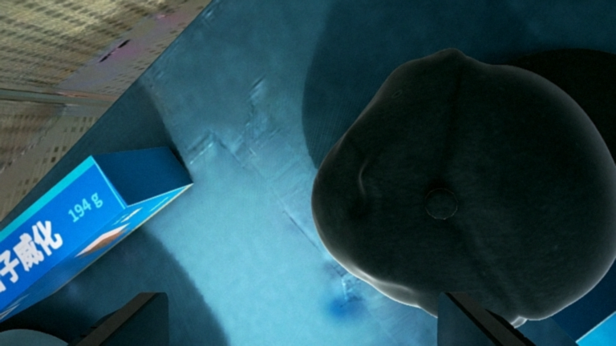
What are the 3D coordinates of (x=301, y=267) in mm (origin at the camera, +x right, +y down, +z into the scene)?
(-7, 92, 323)

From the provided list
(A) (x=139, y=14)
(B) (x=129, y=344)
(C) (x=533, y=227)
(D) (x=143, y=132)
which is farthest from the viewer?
(A) (x=139, y=14)

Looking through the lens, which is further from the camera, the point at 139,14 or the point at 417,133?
the point at 139,14

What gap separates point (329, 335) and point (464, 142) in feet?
0.82

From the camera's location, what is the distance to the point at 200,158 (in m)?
0.32

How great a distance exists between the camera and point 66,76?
567 mm

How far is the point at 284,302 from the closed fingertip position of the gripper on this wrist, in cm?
23.7

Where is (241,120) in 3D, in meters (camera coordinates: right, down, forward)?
(-0.062, -0.049, 0.312)

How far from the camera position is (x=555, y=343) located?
0.973 ft

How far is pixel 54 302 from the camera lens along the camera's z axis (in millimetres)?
376

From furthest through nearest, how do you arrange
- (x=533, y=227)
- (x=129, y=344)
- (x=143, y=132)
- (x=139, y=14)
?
1. (x=139, y=14)
2. (x=143, y=132)
3. (x=533, y=227)
4. (x=129, y=344)

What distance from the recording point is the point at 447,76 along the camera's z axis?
0.592 feet

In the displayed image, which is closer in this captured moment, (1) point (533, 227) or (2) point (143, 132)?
(1) point (533, 227)

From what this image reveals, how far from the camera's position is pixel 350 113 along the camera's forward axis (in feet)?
0.97

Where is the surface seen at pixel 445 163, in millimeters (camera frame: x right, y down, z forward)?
(67, -5, 163)

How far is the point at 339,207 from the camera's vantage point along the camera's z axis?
0.19 meters

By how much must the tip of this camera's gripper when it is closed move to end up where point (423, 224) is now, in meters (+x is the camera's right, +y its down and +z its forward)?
(0.059, -0.021, 0.053)

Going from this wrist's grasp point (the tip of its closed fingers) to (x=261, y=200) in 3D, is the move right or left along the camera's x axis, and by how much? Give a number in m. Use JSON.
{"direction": "left", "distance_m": 0.044}

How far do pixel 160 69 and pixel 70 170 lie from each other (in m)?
0.15

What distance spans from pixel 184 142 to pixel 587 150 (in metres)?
0.30

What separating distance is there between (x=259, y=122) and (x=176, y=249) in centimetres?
15.9

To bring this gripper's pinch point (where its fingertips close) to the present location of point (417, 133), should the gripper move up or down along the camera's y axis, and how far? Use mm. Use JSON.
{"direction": "up", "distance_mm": 67}

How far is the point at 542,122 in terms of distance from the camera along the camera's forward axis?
6.36 inches

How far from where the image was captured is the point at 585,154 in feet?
0.53

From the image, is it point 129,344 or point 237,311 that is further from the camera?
point 237,311

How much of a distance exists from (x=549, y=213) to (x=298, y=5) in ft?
0.80

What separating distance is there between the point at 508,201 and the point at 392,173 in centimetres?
5.3
